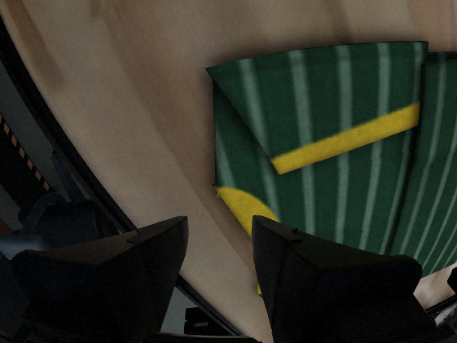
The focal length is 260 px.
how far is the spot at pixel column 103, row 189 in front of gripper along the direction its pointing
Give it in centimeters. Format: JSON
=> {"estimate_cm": 5.9}
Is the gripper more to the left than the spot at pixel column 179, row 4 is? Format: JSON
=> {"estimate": false}
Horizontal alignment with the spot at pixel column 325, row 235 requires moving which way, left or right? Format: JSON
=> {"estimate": "right"}
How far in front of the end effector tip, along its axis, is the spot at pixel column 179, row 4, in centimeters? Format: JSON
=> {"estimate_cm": 2.5}
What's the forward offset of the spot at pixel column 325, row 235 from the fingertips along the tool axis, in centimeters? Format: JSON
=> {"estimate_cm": 7.0}
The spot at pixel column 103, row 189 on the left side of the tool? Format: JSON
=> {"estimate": true}
